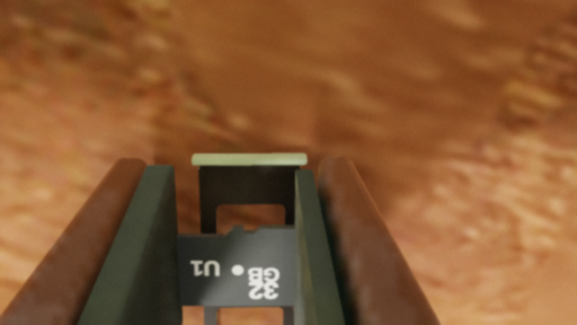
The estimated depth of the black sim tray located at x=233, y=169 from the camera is 9 centimeters.
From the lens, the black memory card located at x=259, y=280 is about 8 centimeters away.
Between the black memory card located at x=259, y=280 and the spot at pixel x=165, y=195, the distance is 2 centimeters.
